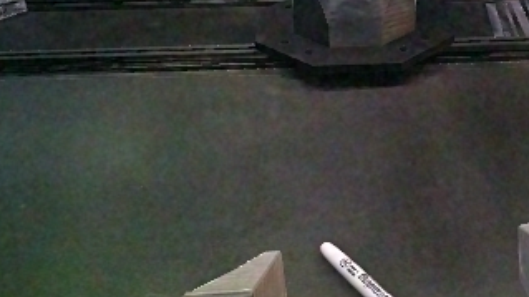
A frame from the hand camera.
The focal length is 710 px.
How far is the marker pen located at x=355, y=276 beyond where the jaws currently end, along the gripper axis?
257 millimetres

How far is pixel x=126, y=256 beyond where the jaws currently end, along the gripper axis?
298 millimetres

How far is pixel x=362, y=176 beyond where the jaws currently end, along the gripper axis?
383 millimetres

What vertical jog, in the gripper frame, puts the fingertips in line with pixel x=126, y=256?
down by 205 millimetres

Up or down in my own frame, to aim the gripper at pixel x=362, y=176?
down

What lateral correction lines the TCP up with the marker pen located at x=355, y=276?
left by 5 millimetres

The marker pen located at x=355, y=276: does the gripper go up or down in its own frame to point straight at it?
down

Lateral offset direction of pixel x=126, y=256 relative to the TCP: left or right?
left

